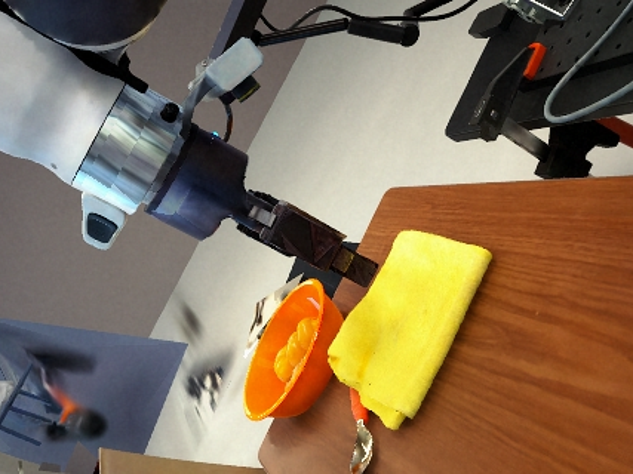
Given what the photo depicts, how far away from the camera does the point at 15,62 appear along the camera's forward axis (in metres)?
0.43

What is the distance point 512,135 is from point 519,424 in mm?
335

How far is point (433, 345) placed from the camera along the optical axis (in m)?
0.53

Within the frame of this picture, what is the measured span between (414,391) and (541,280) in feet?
0.42

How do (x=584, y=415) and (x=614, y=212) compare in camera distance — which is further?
(x=614, y=212)

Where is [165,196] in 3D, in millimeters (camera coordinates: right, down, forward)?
(-105, -28, 479)

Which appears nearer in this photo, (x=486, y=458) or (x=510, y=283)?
(x=486, y=458)

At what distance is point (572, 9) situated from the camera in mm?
655

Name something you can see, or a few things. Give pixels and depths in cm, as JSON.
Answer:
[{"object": "yellow towel", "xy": [415, 347], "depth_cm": 55.1}, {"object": "coiled grey cable", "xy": [593, 49], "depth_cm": 58.5}]

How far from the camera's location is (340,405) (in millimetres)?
646

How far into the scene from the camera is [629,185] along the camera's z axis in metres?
0.44

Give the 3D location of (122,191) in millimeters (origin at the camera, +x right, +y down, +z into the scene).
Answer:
(-133, -31, 471)

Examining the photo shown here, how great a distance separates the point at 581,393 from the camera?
15.40 inches

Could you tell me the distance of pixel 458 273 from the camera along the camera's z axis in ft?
1.78

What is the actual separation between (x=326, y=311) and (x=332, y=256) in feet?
0.69

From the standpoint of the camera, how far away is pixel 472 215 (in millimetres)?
598

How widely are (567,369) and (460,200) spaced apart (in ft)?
0.81

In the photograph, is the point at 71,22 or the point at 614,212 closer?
the point at 71,22
